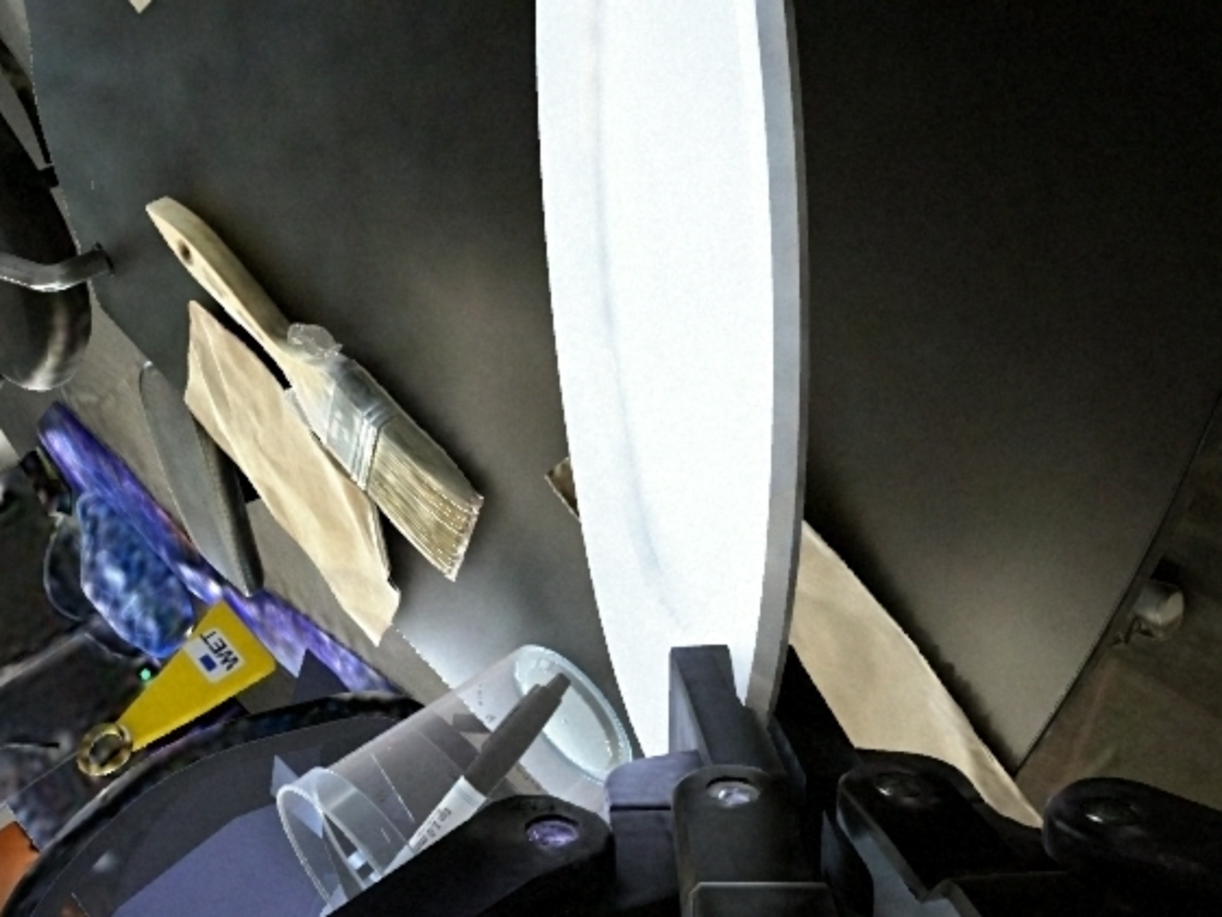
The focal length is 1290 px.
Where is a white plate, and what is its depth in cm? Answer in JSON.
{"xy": [632, 94], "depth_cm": 23.6}
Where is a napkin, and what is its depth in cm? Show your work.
Pixel: (336, 543)
Opposite edges: (189, 336), (398, 606)
Size in pixels = sqrt((398 - 189)^2 + (606 - 336)^2) = 341 px
Physical size: about 16.7 cm
Depth = focal length * physical size / size in pixels = 1290 * 16.7 / 341 = 63.2 cm
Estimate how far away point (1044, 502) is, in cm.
28.7
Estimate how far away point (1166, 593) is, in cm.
112.4
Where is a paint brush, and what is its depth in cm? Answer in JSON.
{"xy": [349, 408], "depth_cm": 50.1}
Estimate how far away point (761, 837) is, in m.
0.118
